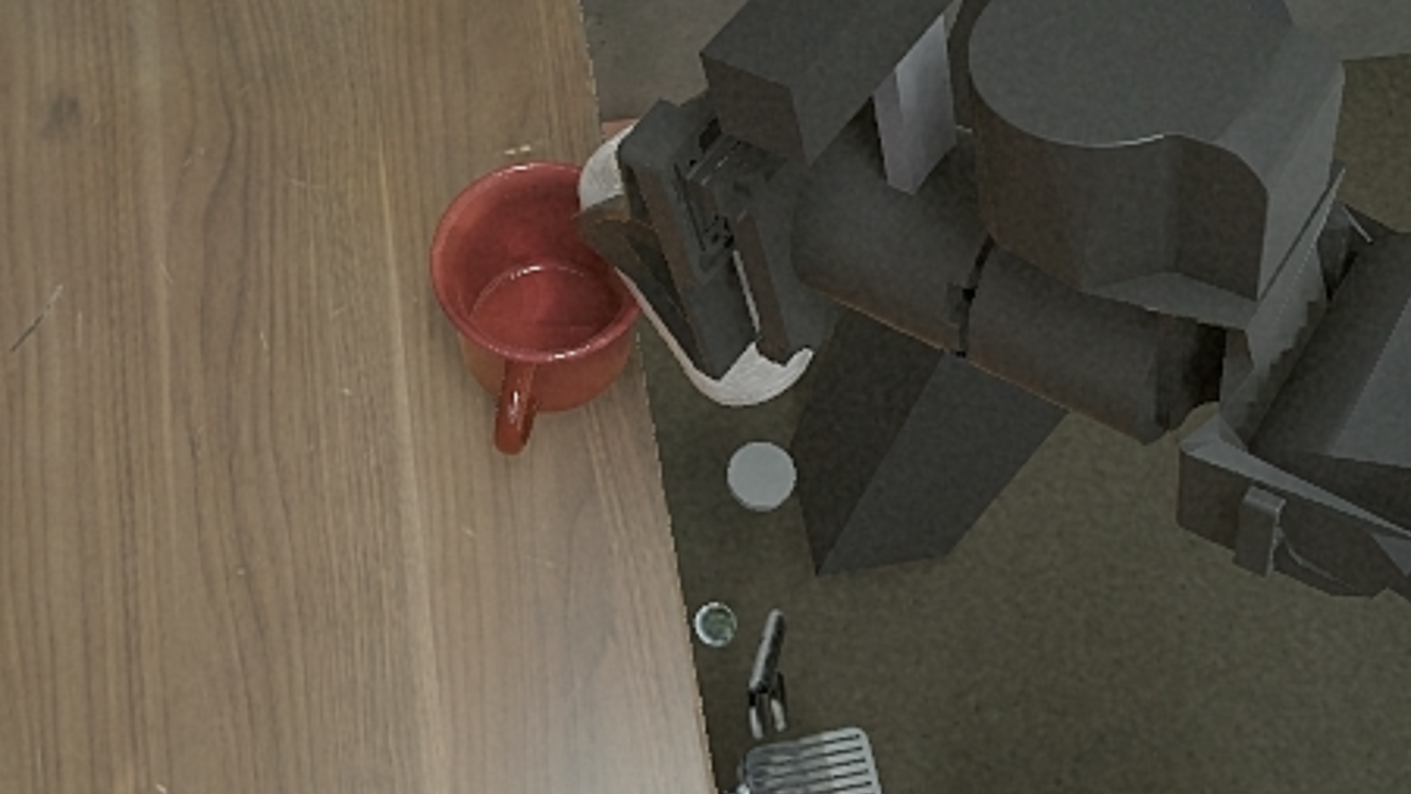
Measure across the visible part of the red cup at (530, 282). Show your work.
Actual size ≈ 11.4 cm
Endpoints: (488, 173), (579, 407)
Apparent size = sqrt((579 - 488)^2 + (407 - 173)^2) = 251 px
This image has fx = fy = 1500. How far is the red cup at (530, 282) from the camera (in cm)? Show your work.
Distance from the camera = focal length * actual size / apparent size = 1500 * 11.4 / 251 = 68.1 cm
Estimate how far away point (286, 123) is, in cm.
74.3
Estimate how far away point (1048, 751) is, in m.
1.49
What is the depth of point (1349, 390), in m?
0.32
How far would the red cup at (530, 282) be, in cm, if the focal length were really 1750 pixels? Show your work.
Distance from the camera = focal length * actual size / apparent size = 1750 * 11.4 / 251 = 79.5 cm
